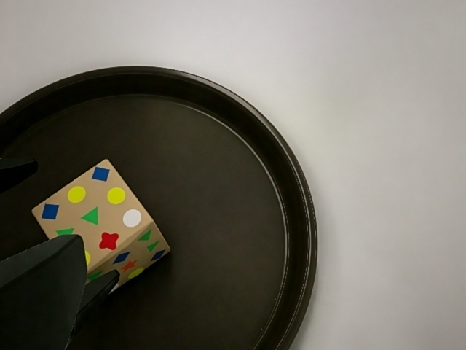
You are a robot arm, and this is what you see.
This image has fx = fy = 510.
**Question:** Is the spot at pixel x=451, y=241 within a radius of 69 cm around the gripper fingertips?
a. Yes
b. No
**Answer:** a

**Question:** How should I move — left/right, up/down — so the gripper aims at the spot at pixel x=437, y=18?
a. right by 15.0 cm; up by 2.9 cm
b. right by 15.0 cm; down by 2.9 cm
c. left by 15.0 cm; up by 2.9 cm
d. left by 15.0 cm; down by 2.9 cm
**Answer:** a

**Question:** Is the gripper pointing at the spot at pixel x=274, y=27 tightly enough, meaning within 3.7 cm?
a. No
b. Yes
**Answer:** b

**Question:** How far forward of the tool tip is the spot at pixel x=437, y=18, along the tool axis?
a. 35.5 cm
b. 71.3 cm
**Answer:** a

**Question:** How far forward of the tool tip is the spot at pixel x=274, y=27, along the tool axis?
a. 20.0 cm
b. 61.7 cm
c. 11.4 cm
d. 35.1 cm
**Answer:** d

